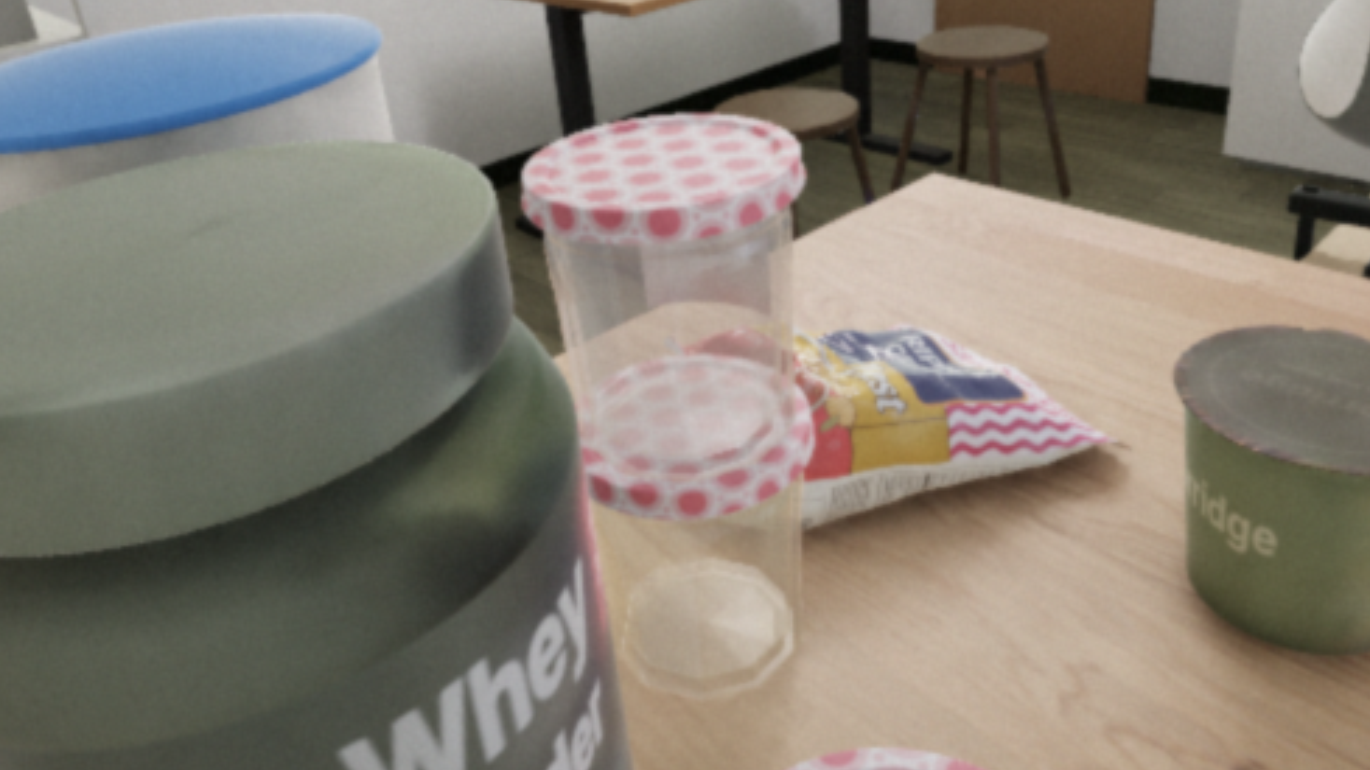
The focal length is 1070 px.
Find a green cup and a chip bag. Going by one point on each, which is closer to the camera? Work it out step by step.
Green cup: at (1273, 410), depth ~ 35.7 cm
Chip bag: at (925, 432), depth ~ 43.7 cm
Depths: 35.7 < 43.7
Closer to the camera: green cup
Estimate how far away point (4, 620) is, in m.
0.15
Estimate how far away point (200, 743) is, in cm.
14.6
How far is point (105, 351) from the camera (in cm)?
14.7
